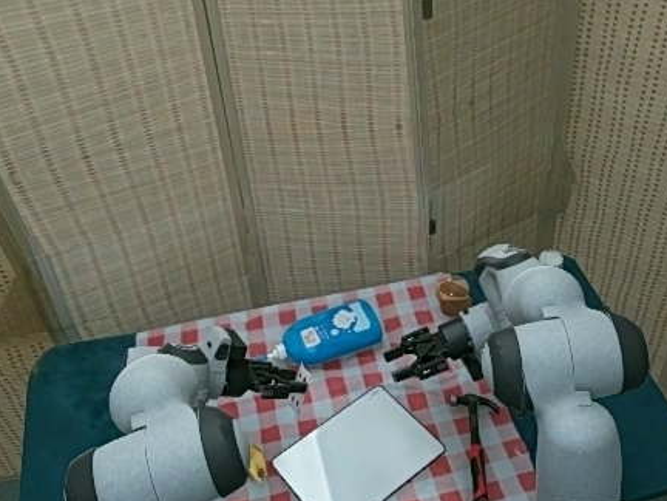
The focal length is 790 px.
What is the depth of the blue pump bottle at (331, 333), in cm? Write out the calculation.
Real size ≈ 23.0 cm
Opposite edges: (285, 349), (378, 317)
Size in pixels = √((378 - 285)² + (349 - 317)²) = 98 px
Depth = focal length · real size / size in pixels = 790 · 23.0 / 98 = 185.4 cm
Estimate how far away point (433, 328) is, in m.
1.914
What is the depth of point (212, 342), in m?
1.431
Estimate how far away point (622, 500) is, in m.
1.567
